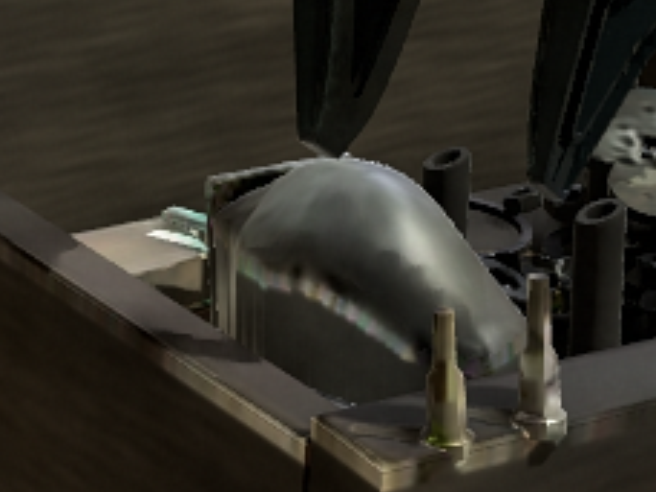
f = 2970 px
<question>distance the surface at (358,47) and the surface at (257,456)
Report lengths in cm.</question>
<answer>about 10.0 cm</answer>
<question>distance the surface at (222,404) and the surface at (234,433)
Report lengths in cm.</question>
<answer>about 0.5 cm</answer>
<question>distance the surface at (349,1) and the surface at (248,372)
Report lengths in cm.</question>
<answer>about 8.0 cm</answer>
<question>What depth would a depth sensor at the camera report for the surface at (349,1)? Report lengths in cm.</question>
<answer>about 55.0 cm</answer>
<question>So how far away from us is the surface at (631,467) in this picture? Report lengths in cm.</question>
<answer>about 50.0 cm</answer>
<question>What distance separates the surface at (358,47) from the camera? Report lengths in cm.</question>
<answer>about 56.5 cm</answer>
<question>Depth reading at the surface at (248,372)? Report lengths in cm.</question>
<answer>about 51.1 cm</answer>
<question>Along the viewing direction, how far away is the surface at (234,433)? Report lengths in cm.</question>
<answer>about 50.5 cm</answer>
